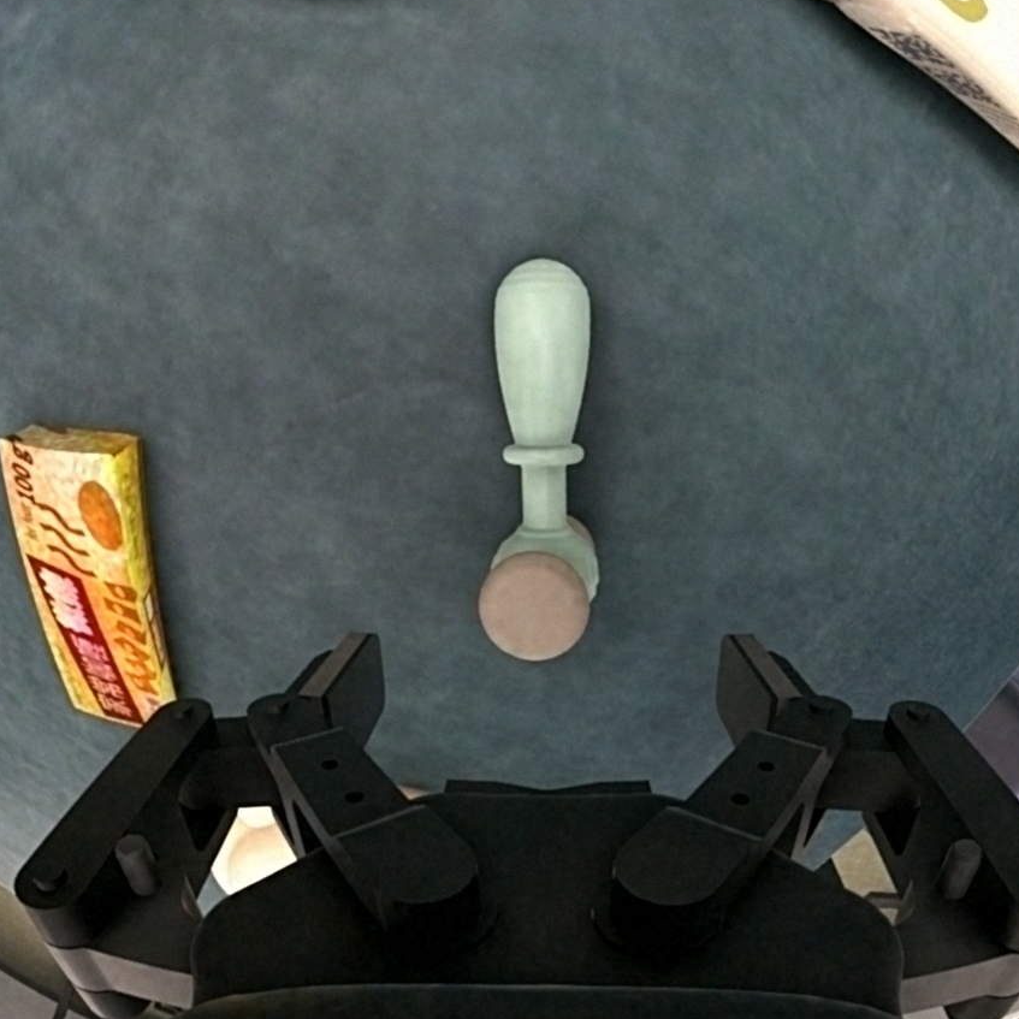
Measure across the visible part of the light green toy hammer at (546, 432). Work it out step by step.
Real size ≈ 12.4 cm
Edges: (535, 660), (556, 261)
Size in pixels = √((556 - 535)² + (660 - 261)²) = 400 px
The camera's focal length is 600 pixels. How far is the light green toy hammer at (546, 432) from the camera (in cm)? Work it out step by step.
Depth = focal length · real size / size in pixels = 600 · 12.4 / 400 = 18.6 cm
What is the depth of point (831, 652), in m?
0.284
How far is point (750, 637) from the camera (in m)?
0.138
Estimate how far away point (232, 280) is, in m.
0.195
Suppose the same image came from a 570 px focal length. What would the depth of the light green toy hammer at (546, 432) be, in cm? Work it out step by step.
Depth = focal length · real size / size in pixels = 570 · 12.4 / 400 = 17.7 cm
